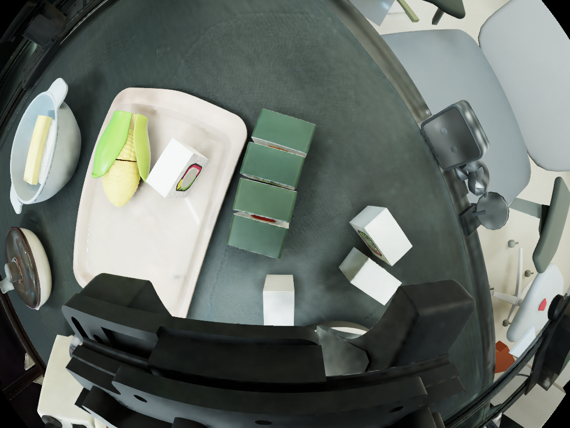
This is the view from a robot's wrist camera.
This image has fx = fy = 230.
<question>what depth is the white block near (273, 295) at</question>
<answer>The camera is 14.9cm from the white block near (273, 295).</answer>
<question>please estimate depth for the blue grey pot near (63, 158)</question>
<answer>Close to 14.1cm.</answer>
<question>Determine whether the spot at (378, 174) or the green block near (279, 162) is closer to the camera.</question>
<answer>The green block near (279, 162), it seems.</answer>
